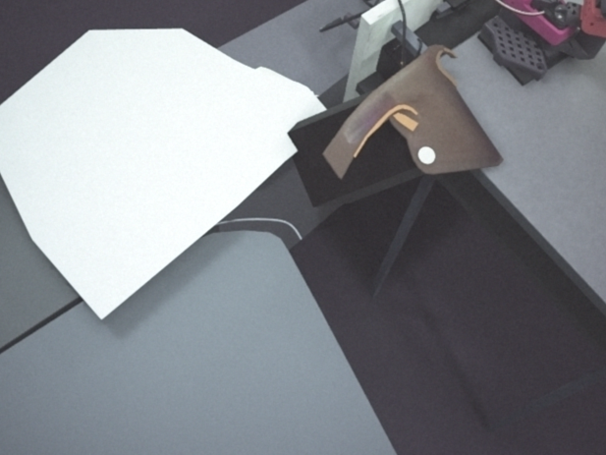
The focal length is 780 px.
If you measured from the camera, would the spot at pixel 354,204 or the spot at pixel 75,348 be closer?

spot at pixel 75,348

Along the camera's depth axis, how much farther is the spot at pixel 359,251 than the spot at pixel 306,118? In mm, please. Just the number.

673

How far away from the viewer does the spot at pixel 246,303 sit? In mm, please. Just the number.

863

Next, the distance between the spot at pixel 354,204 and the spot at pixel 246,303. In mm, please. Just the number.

775

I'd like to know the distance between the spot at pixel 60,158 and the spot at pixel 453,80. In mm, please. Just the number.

440

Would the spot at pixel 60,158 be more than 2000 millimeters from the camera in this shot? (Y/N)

N.

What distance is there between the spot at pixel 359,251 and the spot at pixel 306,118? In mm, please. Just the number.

704

